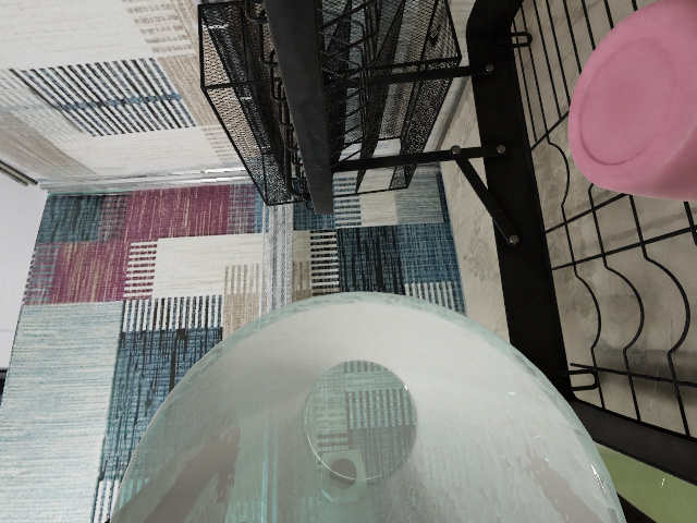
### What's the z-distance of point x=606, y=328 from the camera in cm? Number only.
30.0

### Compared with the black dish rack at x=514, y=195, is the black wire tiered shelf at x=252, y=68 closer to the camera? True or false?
False.

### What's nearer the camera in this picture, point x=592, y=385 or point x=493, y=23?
point x=592, y=385

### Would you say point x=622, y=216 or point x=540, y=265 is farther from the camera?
point x=540, y=265

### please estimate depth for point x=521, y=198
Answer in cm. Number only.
34.2

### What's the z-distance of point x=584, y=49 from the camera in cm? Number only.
30.1

